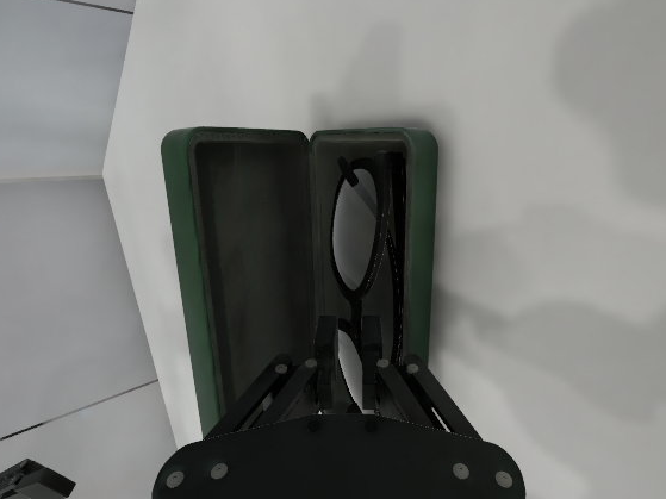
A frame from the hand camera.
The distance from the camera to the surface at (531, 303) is 12.3 cm.
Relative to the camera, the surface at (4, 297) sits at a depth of 64.1 cm.
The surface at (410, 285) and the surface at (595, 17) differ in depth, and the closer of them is the surface at (595, 17).
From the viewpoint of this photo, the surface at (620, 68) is 9.2 cm away.
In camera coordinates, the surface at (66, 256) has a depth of 70.0 cm.
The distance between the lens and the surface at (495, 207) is 12.7 cm.
